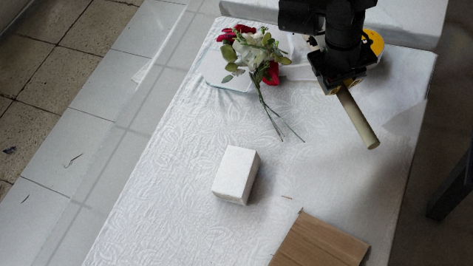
Q: Any idea how wide the white block at (235, 184) is?
A. 7.1 centimetres
B. 31.0 centimetres
C. 14.9 centimetres
A: A. 7.1 centimetres
Q: wondering how long the white block at (235, 184) is
A. 4.3 centimetres
B. 10.4 centimetres
C. 16.3 centimetres
D. 6.7 centimetres
A: B. 10.4 centimetres
Q: How far does the beige roll at (368, 132) sit from the white block at (235, 184)?
A. 64.5 centimetres
B. 103.3 centimetres
C. 25.1 centimetres
D. 40.3 centimetres
A: C. 25.1 centimetres
Q: please estimate depth for the white block at (235, 184)
A. 68.8 centimetres
B. 18.1 centimetres
C. 35.3 centimetres
A: A. 68.8 centimetres
